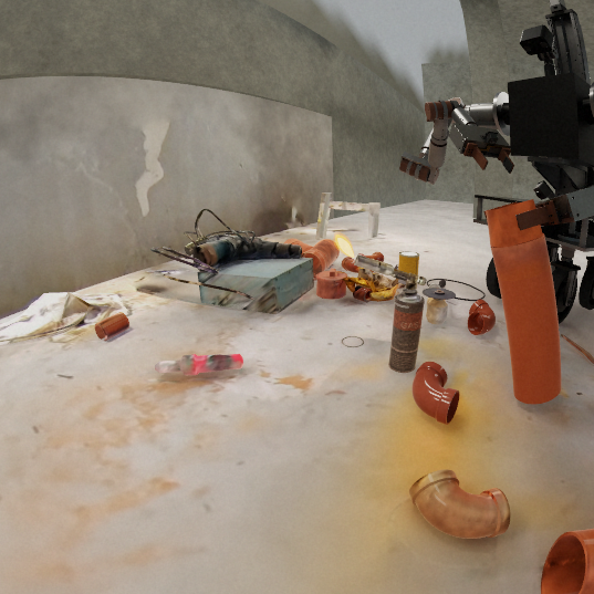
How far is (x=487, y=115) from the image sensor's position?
923 mm

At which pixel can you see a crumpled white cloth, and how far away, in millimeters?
[41,323], 922 millimeters

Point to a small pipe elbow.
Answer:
(478, 522)

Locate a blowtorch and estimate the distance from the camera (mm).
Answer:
(407,352), 664 mm

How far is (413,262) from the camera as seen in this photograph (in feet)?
3.954

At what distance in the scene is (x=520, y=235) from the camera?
0.432 m

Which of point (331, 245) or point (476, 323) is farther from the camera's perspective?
point (331, 245)

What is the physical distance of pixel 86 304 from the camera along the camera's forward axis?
1036 mm

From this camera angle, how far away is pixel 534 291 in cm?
44.0

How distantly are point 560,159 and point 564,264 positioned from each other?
1.082 ft

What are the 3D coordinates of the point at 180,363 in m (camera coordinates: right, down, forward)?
(-0.264, 0.151, 0.684)

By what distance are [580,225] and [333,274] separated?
0.926 m

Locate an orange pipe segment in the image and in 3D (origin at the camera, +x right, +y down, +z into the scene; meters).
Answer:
[539, 311], at (0.419, 0.027, 0.443)

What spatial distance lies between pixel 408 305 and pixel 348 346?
0.235 m

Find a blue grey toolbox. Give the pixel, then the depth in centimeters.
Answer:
(248, 293), 104.7 centimeters

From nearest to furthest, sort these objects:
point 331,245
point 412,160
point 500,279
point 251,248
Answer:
1. point 500,279
2. point 412,160
3. point 251,248
4. point 331,245

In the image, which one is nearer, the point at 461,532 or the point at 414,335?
the point at 461,532

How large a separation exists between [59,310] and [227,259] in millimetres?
722

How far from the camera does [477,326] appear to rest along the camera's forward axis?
839 millimetres

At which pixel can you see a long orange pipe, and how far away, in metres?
(560,541), 0.208 metres

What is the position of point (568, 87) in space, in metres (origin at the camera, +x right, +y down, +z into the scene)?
(0.803, -0.616, 0.553)

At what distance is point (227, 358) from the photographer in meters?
0.700

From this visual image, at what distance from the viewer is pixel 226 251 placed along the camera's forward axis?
45.72 inches
